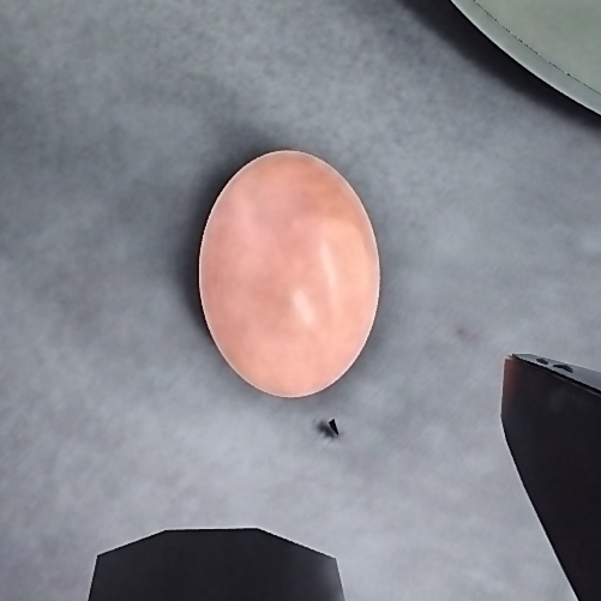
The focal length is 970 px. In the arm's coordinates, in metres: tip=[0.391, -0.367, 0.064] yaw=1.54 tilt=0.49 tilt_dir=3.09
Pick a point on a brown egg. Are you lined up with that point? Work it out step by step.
Brown egg: pixel (264, 282)
Spot straight below the gripper: (222, 448)
Error right in the image ≈ 0.009 m
Error up in the image ≈ 0.032 m
Image right, in the arm's axes = (cos(yaw), sin(yaw)) = (cos(1.54), sin(1.54)) = (0.031, 1.000)
Image up, in the arm's axes = (-sin(yaw), cos(yaw)) = (-1.000, 0.031)
Move = error right · image right + error up · image up = 0.009 · (0.031, 1.000) + 0.032 · (-1.000, 0.031) = (-0.032, 0.010) m
Goal = tip + move = (0.391, -0.367) + (-0.032, 0.010) = (0.359, -0.357) m
Length of the move = √((-0.032)² + 0.010²) = 0.034 m
Lined up (within 0.02 m)? 0.034 ≥ 0.02, so no
